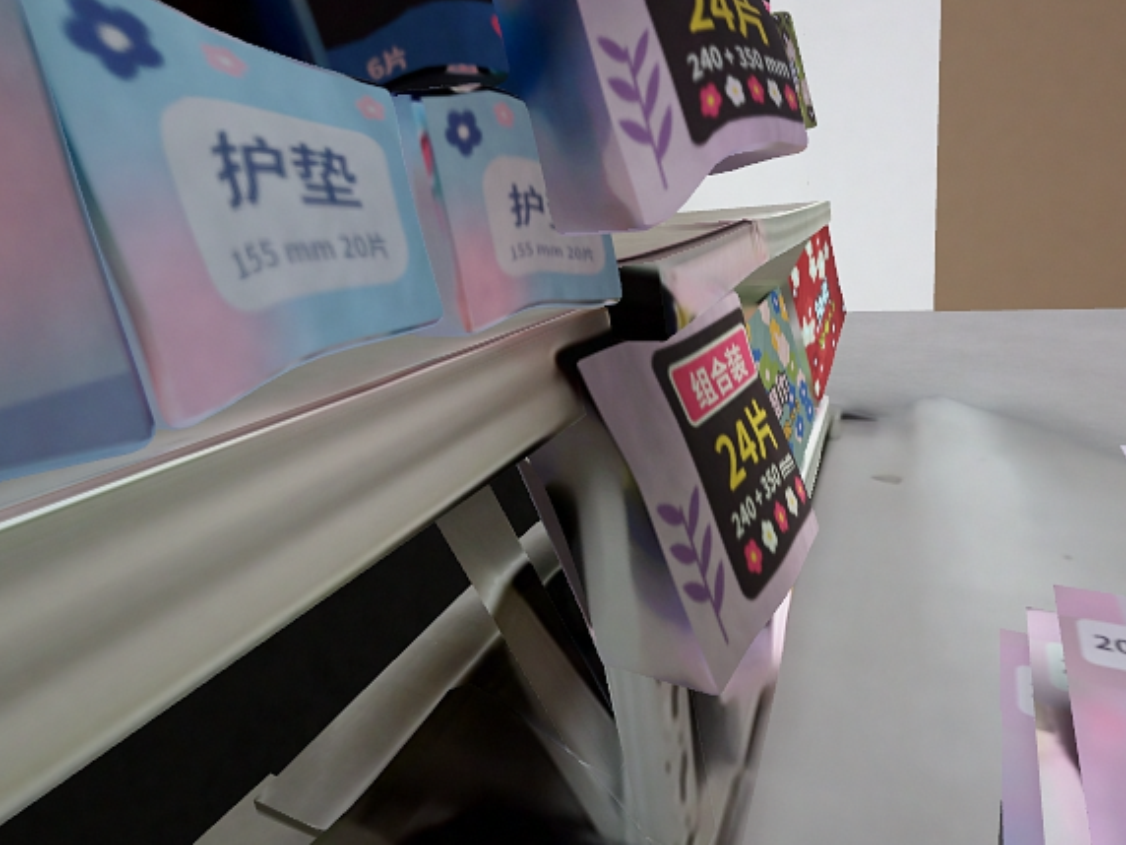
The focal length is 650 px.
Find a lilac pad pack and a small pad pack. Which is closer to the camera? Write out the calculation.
Lilac pad pack: at (684, 479), depth ≈ 34.3 cm
Small pad pack: at (243, 217), depth ≈ 16.0 cm
Compare the depths: 16.0 < 34.3
Answer: small pad pack
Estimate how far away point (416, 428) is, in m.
0.212
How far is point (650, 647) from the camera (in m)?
0.369
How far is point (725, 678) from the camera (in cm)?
36.0
